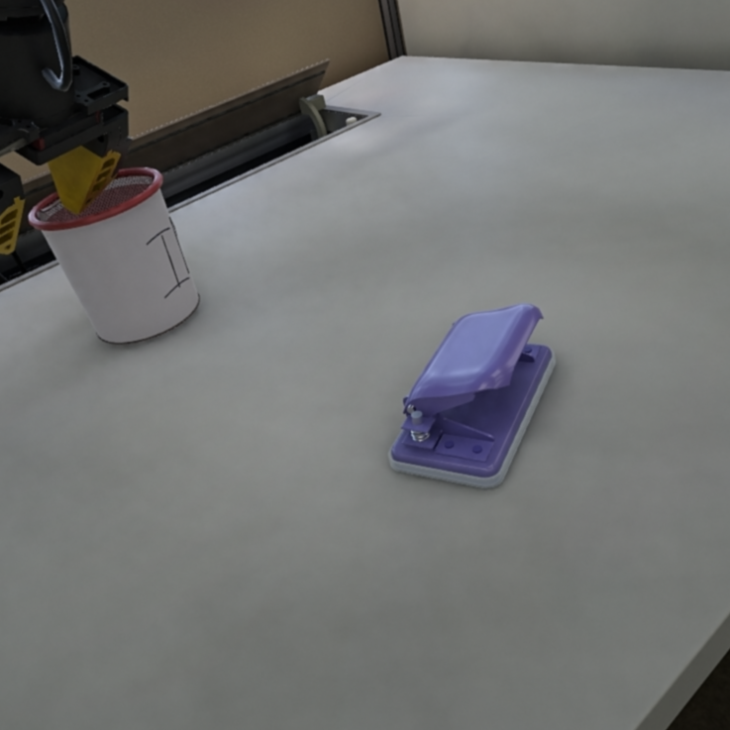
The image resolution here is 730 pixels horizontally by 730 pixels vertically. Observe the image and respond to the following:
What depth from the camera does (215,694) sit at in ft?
0.902

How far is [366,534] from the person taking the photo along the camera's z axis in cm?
32.4

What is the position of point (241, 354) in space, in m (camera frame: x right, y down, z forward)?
(-0.081, -0.007, 0.473)

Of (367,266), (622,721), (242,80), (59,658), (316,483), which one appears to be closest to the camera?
(622,721)

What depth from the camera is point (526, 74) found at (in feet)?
2.795

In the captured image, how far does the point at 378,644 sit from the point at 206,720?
6.9cm

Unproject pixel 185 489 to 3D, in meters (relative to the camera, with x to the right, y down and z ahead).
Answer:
(-0.093, 0.064, 0.375)

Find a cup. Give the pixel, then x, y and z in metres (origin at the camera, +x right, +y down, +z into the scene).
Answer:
(154,294), at (-0.146, -0.049, 0.499)

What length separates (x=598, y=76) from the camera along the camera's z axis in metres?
0.788

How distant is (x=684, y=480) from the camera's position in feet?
1.016

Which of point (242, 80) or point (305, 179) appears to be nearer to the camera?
point (305, 179)

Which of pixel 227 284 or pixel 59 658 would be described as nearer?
pixel 59 658

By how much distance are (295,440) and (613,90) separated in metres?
0.560

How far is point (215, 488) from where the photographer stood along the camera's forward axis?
0.370m

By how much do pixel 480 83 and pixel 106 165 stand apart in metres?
0.545

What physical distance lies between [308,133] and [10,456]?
0.629 metres

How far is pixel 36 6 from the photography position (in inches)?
13.55

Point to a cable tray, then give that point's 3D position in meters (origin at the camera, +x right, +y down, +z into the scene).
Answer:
(248, 159), at (-0.145, -0.254, 0.893)

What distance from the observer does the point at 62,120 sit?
1.301 feet

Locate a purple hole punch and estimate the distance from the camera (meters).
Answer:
(473,394), 0.320 meters
